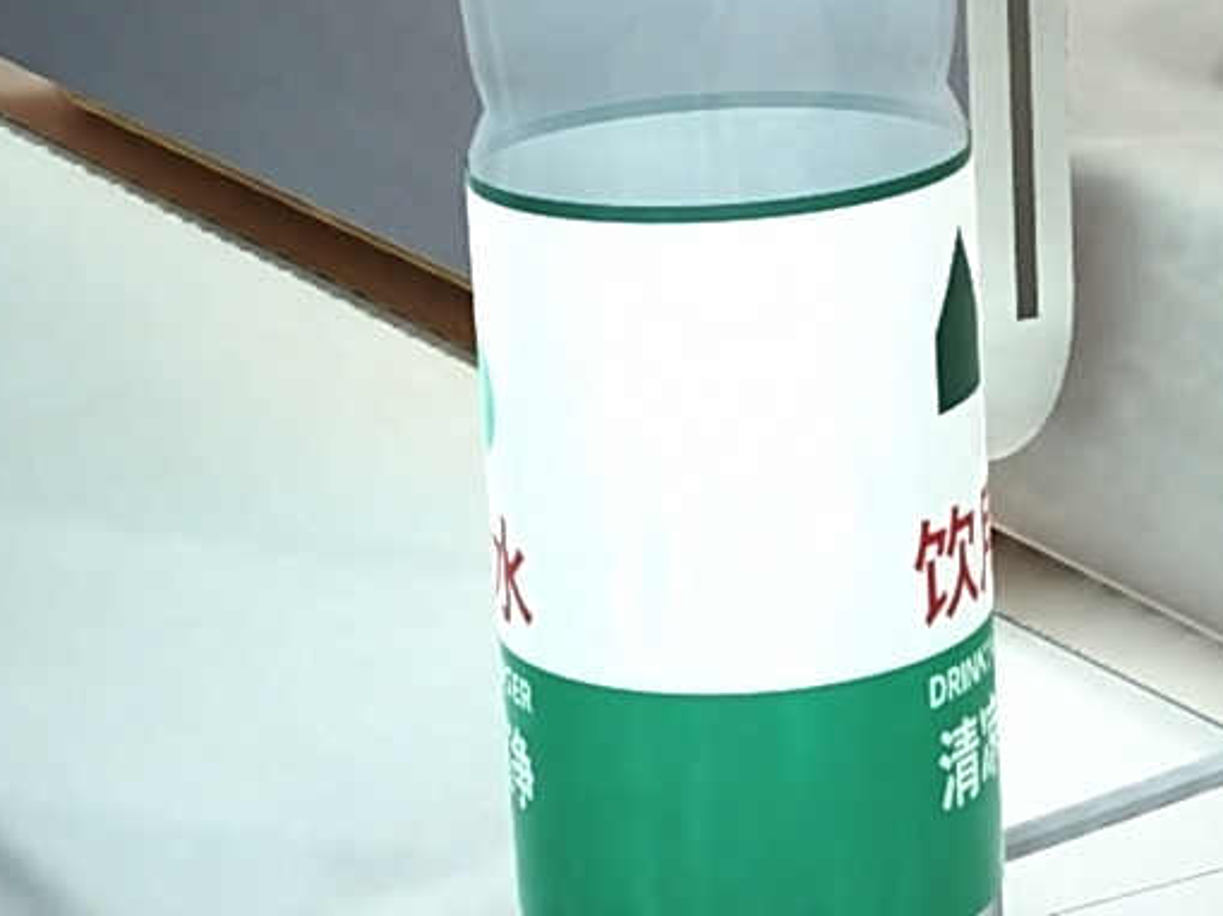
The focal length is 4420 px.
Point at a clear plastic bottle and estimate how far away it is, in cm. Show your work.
Location: (643, 478)
Edges: (465, 176), (973, 153)
Apparent span = √((973 − 465)² + (176 − 153)²) = 509 px
True span ≈ 5.7 cm
Depth = focal length × true span / apparent span = 4420 × 5.7 / 509 = 49.5 cm
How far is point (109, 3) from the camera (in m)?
1.03
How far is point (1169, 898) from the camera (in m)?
0.60
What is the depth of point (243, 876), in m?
0.63
